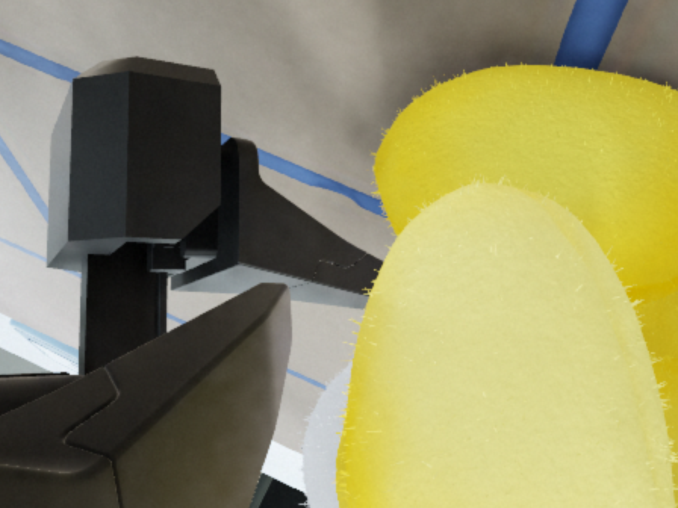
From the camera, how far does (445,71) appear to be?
0.192m

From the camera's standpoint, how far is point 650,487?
0.279 feet

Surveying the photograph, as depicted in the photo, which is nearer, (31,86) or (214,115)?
(214,115)

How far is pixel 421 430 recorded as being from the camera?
9.1cm

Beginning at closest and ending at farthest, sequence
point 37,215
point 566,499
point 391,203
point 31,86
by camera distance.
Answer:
point 566,499 < point 391,203 < point 31,86 < point 37,215

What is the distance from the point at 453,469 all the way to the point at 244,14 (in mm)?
161

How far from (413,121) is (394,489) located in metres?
0.098

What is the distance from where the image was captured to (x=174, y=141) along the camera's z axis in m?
0.155

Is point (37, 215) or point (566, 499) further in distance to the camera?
point (37, 215)

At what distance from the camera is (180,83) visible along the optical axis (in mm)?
157

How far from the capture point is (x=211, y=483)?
8.2 cm

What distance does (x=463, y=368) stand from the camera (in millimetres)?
88

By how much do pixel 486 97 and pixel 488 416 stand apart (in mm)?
95

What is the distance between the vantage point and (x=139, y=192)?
0.495ft

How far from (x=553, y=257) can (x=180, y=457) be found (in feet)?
0.158

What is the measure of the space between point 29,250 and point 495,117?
0.441m

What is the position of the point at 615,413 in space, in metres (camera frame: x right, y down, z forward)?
(0.032, 0.019, 0.085)

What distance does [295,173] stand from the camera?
27.2 cm

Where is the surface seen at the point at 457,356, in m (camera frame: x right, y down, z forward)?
(0.014, 0.012, 0.089)

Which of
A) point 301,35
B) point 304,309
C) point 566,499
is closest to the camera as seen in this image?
point 566,499

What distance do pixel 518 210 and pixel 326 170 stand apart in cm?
17.1

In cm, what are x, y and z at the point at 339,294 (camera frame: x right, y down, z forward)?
(0.0, 1.0, 18.6)

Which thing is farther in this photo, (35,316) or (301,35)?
(35,316)
